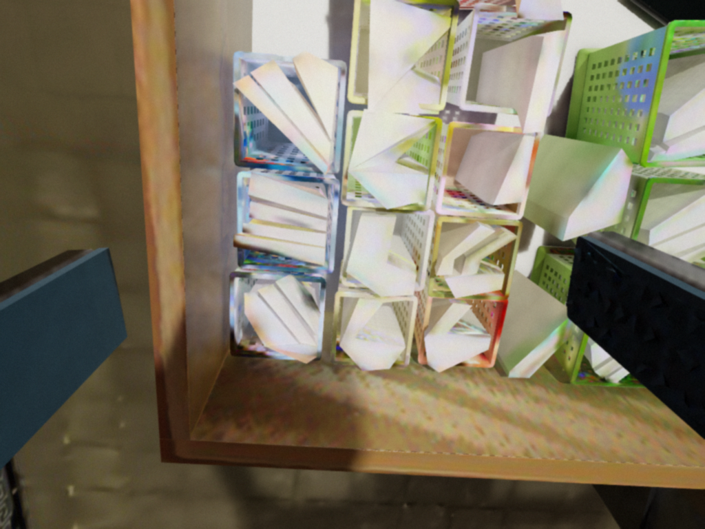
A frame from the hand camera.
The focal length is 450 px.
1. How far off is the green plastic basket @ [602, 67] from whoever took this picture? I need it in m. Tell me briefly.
The camera is separated from the green plastic basket @ [602, 67] by 0.386 m.
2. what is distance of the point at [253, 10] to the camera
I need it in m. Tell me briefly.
From where the picture was taken, the point at [253, 10] is about 0.400 m away.
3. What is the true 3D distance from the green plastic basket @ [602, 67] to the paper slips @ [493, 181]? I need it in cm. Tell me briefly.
The distance of the green plastic basket @ [602, 67] from the paper slips @ [493, 181] is about 14.8 cm.
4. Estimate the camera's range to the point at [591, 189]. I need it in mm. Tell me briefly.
The point at [591, 189] appears at a camera distance of 338 mm.
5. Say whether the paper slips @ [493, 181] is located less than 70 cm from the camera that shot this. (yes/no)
yes
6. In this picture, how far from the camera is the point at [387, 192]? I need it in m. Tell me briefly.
Relative to the camera, the point at [387, 192] sits at a depth of 0.343 m.
